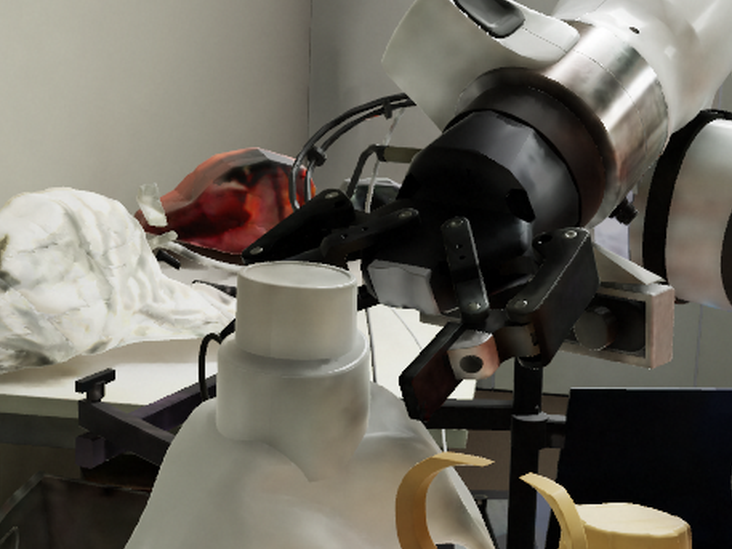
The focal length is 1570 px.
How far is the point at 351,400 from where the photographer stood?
58.1 cm

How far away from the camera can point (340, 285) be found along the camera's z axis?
579 millimetres

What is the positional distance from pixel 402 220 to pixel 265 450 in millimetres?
134

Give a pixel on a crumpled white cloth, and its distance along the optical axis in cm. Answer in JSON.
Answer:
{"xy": [55, 295], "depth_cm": 220.7}

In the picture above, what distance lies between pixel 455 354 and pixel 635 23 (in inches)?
8.49

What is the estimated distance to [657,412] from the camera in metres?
1.565

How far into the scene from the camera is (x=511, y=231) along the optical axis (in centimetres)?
64.6

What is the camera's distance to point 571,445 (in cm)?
158.5

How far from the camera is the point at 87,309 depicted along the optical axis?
2.227 metres

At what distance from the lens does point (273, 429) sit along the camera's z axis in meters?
0.575

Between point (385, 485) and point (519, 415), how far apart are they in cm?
83.1

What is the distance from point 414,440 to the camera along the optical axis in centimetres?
60.2

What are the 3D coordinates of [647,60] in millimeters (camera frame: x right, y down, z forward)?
(128, -97, 710)

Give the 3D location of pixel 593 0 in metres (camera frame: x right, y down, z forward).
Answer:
(0.107, -0.129, 0.739)
